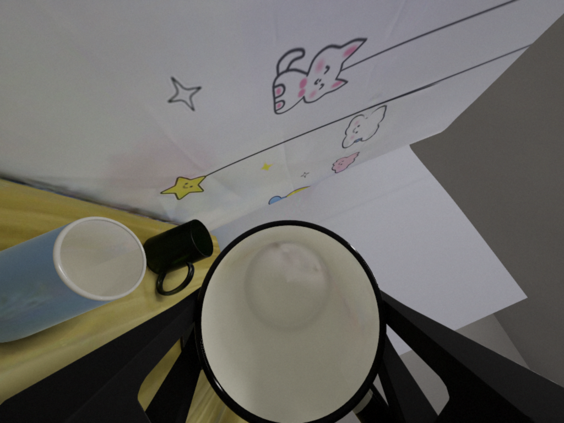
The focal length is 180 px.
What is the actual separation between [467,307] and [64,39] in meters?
0.994

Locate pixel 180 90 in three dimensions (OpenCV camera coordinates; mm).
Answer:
(-110, -132, 191)

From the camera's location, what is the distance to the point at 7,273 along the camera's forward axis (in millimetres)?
127

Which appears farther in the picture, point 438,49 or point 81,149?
point 438,49

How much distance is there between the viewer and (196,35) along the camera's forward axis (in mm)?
156

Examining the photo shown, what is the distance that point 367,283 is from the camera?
0.281 feet

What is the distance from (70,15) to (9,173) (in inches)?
7.28

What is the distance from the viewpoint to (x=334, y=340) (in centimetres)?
11.0

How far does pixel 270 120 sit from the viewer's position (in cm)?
29.9

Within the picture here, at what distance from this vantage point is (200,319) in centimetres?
7.9

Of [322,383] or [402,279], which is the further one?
[402,279]

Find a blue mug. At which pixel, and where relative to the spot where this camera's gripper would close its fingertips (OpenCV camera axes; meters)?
[43, 264], offset (-0.175, -0.009, 0.015)

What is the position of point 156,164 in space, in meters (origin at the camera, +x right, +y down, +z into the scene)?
(-0.192, -0.072, 0.268)

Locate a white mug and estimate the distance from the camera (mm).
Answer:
(280, 285), 161 mm

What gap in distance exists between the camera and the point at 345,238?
0.674 metres

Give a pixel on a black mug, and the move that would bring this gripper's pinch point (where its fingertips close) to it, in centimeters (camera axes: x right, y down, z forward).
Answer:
[160, 259], offset (-22.1, 3.9, 20.2)

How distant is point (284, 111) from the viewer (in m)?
0.294

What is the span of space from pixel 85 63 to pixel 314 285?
0.267 metres

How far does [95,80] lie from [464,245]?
97.3 centimetres

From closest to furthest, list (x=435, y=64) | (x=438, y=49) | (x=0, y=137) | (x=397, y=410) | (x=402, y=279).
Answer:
(x=397, y=410)
(x=0, y=137)
(x=438, y=49)
(x=435, y=64)
(x=402, y=279)
